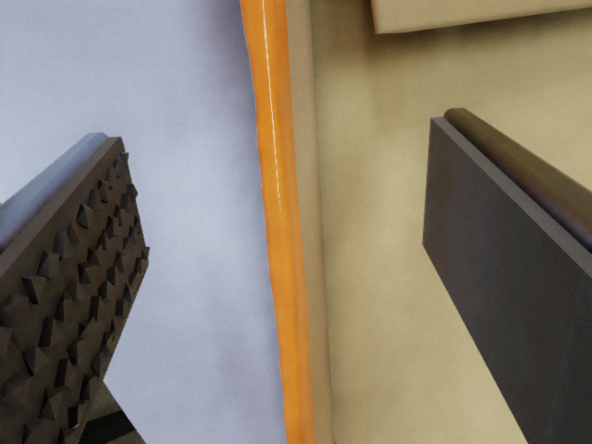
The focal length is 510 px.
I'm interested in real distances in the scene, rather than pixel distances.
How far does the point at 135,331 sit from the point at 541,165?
0.13 m

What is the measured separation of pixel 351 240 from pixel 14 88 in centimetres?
9.0

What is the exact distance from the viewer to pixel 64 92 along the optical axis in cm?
12.1

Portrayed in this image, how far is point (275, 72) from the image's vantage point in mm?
86

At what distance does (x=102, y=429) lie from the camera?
1007 mm

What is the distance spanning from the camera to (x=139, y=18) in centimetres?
11.5

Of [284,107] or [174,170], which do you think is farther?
[174,170]

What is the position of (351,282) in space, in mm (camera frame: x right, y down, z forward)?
(15, 17, 142)

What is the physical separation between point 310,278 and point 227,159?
0.04m

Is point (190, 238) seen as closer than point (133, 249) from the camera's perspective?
No

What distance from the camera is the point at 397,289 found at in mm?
143

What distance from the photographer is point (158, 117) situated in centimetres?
12.5

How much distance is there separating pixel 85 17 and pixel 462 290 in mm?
98

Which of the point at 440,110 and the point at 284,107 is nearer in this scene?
the point at 284,107

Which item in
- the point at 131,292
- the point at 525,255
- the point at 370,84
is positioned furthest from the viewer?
the point at 370,84

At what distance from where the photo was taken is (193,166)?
0.13 metres

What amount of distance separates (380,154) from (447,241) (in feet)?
0.16

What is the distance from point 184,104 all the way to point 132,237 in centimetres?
5.0

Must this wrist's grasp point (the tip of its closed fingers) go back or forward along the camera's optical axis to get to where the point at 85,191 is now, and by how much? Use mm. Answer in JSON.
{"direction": "back", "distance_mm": 23}

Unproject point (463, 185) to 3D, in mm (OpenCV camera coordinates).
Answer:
(23, -5, 71)

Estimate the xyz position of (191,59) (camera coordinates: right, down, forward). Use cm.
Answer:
(-2.4, -3.8, 11.9)

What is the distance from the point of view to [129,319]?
152mm

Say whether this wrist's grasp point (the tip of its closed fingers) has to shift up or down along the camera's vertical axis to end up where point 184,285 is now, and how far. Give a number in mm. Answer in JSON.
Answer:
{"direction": "down", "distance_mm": 23}

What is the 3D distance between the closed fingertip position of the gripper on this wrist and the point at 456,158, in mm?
31

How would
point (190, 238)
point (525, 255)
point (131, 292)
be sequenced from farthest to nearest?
point (190, 238), point (131, 292), point (525, 255)

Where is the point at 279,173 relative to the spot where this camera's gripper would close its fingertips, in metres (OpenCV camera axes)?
(-0.001, -0.004, 0.003)

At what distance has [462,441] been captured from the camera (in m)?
0.17
